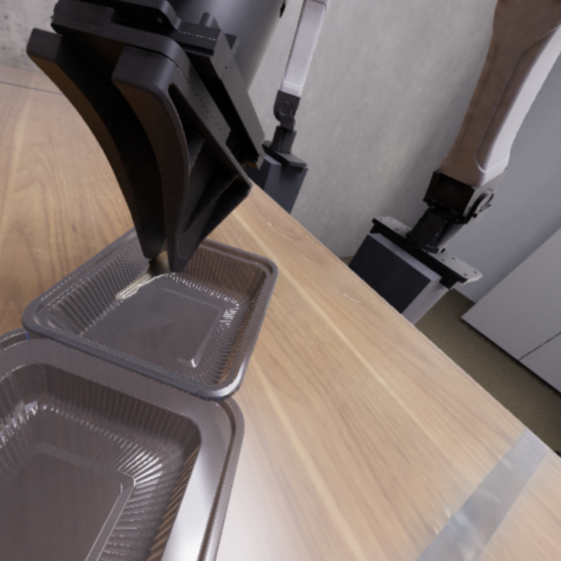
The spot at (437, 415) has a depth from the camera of 24.4 cm.
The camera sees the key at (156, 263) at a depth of 18.2 cm.
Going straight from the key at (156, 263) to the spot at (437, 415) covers 26.3 cm.
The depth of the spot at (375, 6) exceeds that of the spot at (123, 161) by 106.6 cm.
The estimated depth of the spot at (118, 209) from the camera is 31.5 cm.
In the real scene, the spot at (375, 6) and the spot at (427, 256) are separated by 133.7 cm, point to point.
